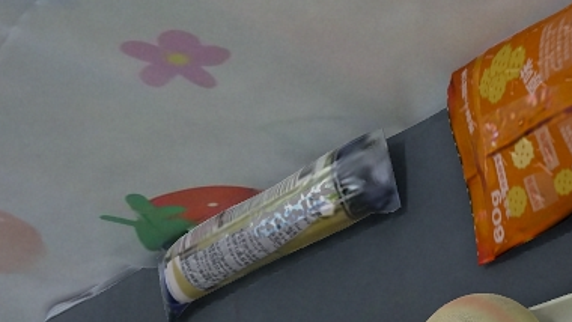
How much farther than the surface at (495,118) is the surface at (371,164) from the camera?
8.8 cm.
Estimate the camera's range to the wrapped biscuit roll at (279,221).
71.1 cm.
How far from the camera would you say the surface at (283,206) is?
70.8 cm.
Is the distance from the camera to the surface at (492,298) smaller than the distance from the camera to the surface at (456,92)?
Yep.
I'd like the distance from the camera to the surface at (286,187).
71.3 cm.
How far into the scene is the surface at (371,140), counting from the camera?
67.6 cm.
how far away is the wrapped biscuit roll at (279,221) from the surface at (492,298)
23.5 cm.
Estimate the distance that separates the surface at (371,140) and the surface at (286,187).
8.0 cm.
